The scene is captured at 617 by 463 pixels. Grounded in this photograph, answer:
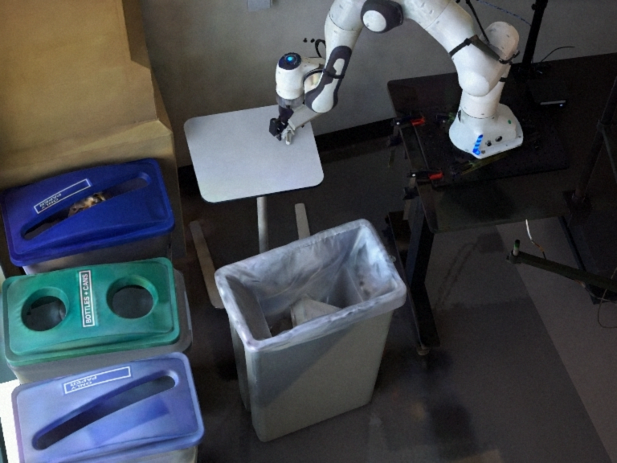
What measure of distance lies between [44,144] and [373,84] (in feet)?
4.353

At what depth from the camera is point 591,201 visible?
133.51 inches

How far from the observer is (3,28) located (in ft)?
10.149

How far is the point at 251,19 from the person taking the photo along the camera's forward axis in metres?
3.790

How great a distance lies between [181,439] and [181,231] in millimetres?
1107

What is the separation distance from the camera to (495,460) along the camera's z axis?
3773 millimetres

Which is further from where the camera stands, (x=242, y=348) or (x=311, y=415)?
(x=311, y=415)

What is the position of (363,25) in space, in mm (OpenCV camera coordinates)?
(153, -573, 3159)

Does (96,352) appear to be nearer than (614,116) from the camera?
Yes

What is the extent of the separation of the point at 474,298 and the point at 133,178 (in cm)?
133.3

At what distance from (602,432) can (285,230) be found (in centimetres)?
134.9

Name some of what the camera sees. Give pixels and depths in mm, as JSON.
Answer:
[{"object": "white bin liner", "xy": [324, 263], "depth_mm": 3344}, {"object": "small white side table", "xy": [243, 154], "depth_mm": 3686}, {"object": "green lid", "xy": [87, 292], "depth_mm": 3292}, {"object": "blue slotted lid", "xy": [101, 220], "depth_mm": 3469}]

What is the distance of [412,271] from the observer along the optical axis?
3.979 metres

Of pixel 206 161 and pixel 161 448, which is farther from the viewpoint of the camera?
pixel 206 161

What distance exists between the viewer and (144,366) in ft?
10.499

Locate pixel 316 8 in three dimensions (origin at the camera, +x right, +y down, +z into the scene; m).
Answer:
(0.026, -0.753, 3.841)

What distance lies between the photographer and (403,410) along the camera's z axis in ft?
12.694

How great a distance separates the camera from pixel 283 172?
11.975 ft
